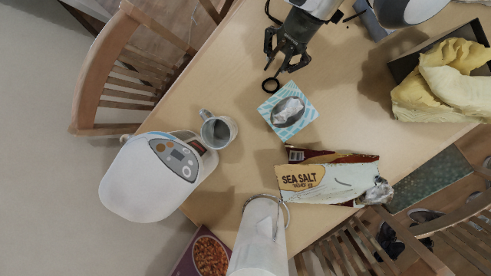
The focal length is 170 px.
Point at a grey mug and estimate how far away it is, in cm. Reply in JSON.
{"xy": [224, 130], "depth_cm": 59.7}
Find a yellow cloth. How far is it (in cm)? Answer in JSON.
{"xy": [446, 96], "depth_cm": 37.0}
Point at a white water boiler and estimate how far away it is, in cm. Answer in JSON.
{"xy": [156, 192], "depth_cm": 39.5}
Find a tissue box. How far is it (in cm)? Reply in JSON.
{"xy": [294, 114], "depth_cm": 43.6}
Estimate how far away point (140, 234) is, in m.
0.55
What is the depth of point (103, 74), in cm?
57.1
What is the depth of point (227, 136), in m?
0.60
